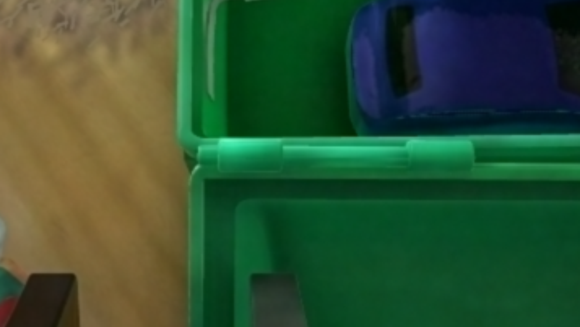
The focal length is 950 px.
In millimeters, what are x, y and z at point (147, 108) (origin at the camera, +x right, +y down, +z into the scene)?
(-32, -12, 209)

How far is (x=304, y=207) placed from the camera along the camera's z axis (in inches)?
6.67

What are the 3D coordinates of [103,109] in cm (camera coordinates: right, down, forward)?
(-4.1, -1.2, 20.8)

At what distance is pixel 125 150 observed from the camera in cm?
20.5

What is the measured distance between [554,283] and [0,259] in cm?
11.0

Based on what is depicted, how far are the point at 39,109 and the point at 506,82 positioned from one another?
99 millimetres

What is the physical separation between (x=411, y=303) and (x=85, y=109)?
8.2 cm

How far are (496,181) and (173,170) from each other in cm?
7.7

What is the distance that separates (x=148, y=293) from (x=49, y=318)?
0.230 ft

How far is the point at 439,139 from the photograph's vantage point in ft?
0.474

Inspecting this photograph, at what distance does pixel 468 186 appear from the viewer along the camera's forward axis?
15.4 centimetres

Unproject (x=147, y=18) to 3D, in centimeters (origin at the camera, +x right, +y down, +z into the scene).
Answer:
(-3.3, -3.3, 21.7)

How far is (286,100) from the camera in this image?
20.9cm

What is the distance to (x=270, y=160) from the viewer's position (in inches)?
5.48

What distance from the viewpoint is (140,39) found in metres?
0.215

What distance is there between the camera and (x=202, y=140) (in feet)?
0.465

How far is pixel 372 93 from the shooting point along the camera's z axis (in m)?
0.194
